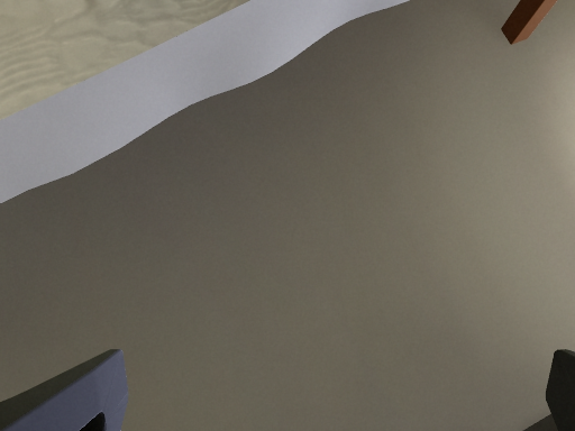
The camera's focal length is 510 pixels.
Q: The spot at pixel 238,24 and the spot at pixel 98,403: which is further from the camera?
A: I think the spot at pixel 238,24.
Q: Order the spot at pixel 56,129 and the spot at pixel 30,418 by distance to the camera: which is closest?
A: The spot at pixel 30,418 is in front.
Q: Checking: how far is the spot at pixel 300,1 from my camera right now?
A: It's about 15.8 inches away.
Q: The spot at pixel 179,107 — depth?
A: About 17.9 inches from the camera.
